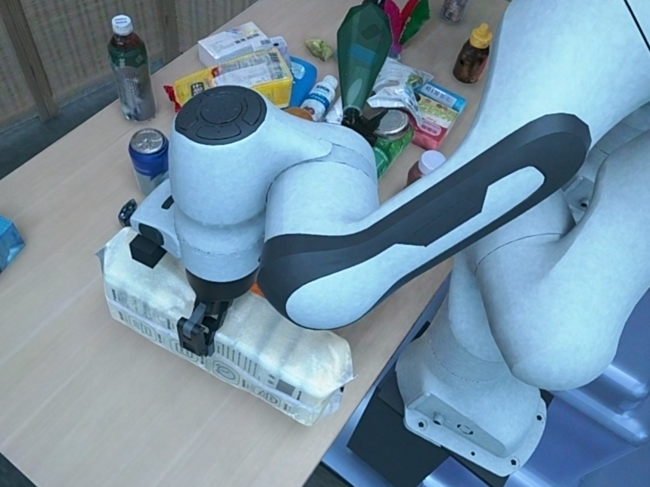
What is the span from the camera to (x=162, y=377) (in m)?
0.849

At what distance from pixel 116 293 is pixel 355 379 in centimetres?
36.8

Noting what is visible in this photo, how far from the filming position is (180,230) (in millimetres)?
527

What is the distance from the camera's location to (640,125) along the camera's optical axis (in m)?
0.929

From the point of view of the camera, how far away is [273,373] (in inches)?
25.81

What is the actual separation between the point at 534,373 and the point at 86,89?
6.302 ft

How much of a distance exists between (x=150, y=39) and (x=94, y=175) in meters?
1.240

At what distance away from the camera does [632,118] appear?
0.927 meters

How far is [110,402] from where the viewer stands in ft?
2.696

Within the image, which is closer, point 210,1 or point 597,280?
point 597,280

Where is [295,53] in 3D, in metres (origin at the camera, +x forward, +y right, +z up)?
(1.264, -0.063, 0.407)

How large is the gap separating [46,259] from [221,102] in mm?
612

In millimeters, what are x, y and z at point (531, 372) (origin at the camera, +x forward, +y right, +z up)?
(540, 185, -116)

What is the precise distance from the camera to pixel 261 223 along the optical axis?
1.739 feet

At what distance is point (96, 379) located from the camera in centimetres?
83.7

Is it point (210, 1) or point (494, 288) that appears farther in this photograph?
point (210, 1)

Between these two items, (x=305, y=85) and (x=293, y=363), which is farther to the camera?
(x=305, y=85)
